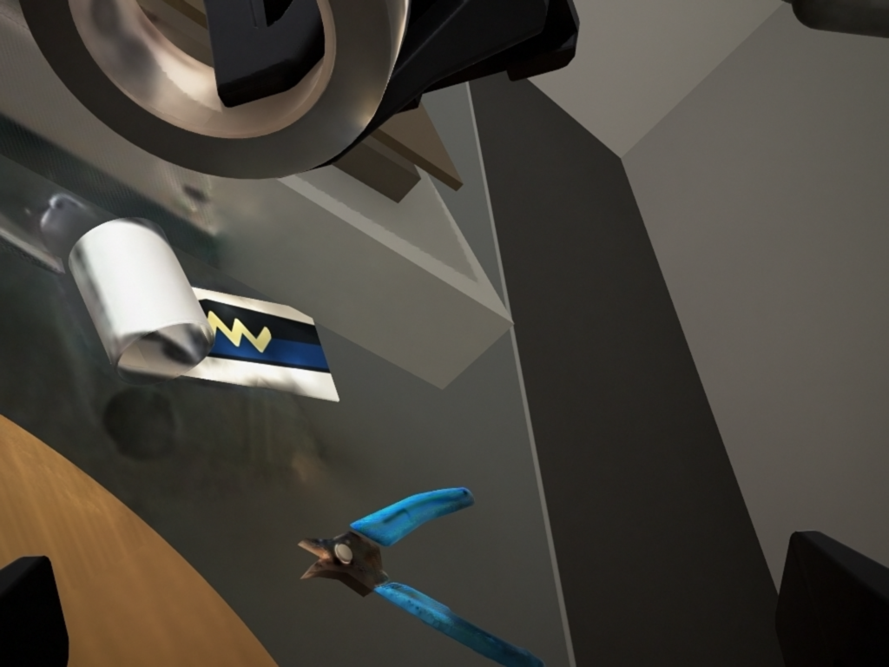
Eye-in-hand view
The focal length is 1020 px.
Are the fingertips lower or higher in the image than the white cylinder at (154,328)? lower
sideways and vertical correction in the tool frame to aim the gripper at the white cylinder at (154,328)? left 8.8 centimeters / down 8.6 centimeters
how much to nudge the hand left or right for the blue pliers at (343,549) left 2.6 centimeters
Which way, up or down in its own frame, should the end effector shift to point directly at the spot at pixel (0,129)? down
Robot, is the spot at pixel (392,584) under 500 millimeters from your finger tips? yes
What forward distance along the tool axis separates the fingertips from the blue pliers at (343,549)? around 21.5 centimeters
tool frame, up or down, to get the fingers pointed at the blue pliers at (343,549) down
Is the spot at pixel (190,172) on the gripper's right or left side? left
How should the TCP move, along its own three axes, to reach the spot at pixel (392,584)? left 0.8 centimeters / down 19.0 centimeters / forward 21.4 centimeters
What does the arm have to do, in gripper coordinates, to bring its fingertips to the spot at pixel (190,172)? left 8.9 centimeters / down 6.2 centimeters / forward 32.6 centimeters
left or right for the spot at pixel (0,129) left
